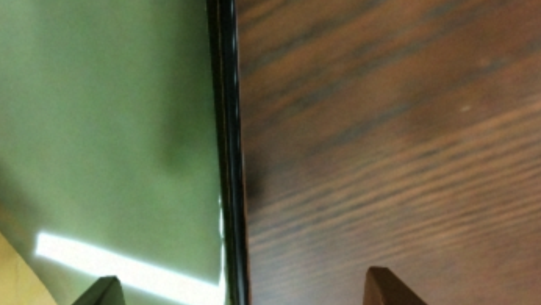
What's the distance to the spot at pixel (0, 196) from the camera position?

Estimated at 11.6 centimeters.

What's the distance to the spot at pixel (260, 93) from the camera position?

Estimated at 10.8 centimeters.

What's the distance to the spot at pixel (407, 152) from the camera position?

Estimated at 11.2 centimeters.

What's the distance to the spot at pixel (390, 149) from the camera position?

Estimated at 11.2 centimeters.

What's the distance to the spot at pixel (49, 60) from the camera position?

Estimated at 9.9 centimeters.

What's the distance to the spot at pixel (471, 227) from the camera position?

Estimated at 11.9 centimeters.

